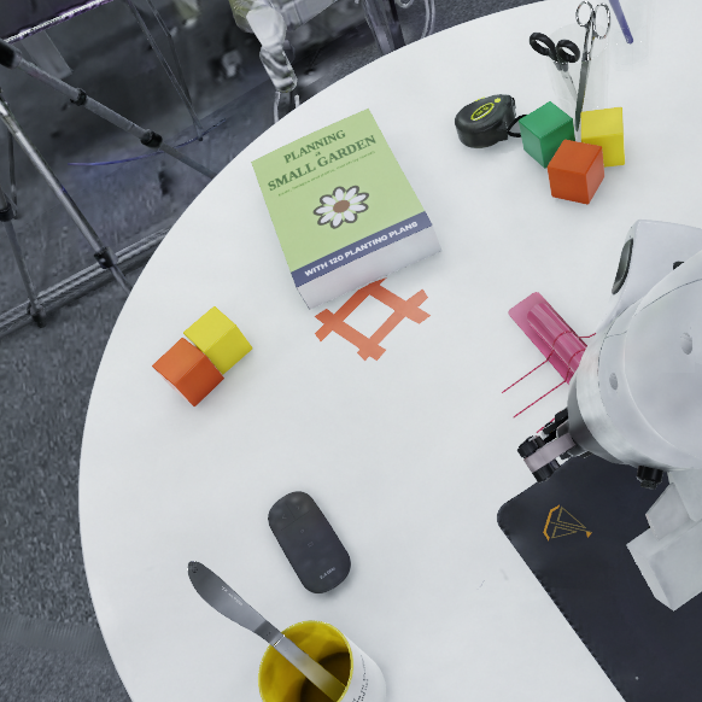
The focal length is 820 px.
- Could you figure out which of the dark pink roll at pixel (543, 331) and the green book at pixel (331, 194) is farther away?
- The green book.
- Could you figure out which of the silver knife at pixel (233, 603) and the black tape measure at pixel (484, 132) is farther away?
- The black tape measure.
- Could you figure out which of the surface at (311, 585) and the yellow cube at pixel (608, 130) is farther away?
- The yellow cube at pixel (608, 130).
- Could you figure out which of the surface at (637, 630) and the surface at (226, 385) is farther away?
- The surface at (226, 385).
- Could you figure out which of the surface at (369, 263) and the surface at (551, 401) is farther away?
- The surface at (369, 263).
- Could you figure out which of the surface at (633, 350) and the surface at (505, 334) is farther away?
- The surface at (505, 334).
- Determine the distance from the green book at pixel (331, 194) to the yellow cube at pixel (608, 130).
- 348 millimeters.
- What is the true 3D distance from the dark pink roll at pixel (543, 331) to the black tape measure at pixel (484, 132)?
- 330 millimeters.
